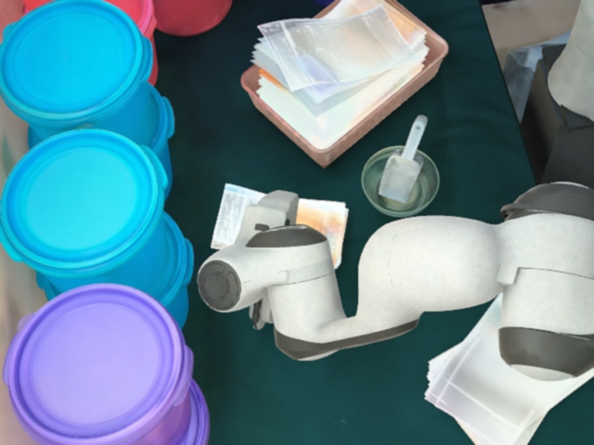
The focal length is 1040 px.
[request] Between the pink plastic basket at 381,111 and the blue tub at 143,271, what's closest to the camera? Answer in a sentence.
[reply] The blue tub is nearer.
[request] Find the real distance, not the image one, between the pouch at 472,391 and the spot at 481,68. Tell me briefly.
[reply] About 0.61m apart.
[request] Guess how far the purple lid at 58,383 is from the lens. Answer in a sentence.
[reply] I'd say 1.22m.
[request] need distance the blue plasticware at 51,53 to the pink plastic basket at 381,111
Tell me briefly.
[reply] Best guess: 0.56m.
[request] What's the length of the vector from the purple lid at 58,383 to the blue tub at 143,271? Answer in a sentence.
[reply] The distance is about 0.22m.
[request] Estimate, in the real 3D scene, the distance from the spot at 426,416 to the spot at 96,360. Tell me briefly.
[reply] Roughly 0.56m.
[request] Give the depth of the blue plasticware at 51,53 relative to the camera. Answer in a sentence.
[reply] Its depth is about 1.45m.
